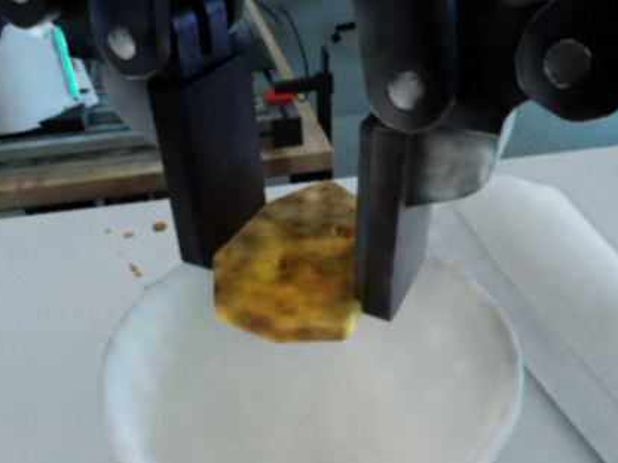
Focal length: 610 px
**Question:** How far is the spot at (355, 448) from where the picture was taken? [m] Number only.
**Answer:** 0.201

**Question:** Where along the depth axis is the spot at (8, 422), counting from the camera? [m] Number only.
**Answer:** 0.264

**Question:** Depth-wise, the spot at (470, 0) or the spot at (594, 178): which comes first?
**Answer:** spot at (470, 0)

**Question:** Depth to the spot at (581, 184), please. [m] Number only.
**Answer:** 0.408

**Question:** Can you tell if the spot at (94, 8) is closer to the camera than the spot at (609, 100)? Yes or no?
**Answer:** no

